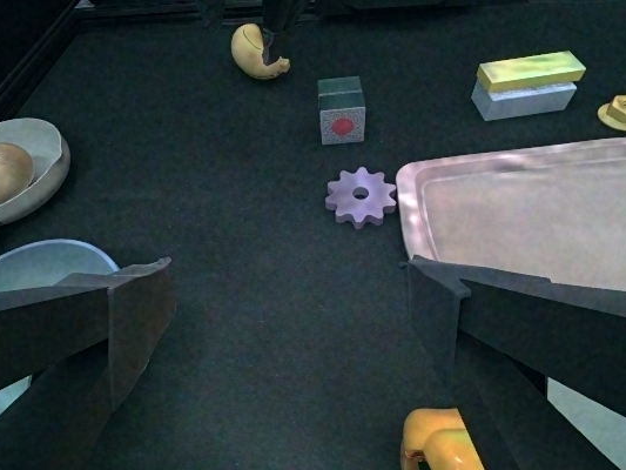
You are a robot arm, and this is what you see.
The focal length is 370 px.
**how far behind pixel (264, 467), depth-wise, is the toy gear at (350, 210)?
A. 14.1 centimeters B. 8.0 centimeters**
B

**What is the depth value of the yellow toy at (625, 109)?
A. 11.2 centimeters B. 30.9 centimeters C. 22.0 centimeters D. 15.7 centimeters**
B

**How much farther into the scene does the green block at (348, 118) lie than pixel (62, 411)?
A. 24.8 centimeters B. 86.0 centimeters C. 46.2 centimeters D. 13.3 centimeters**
A

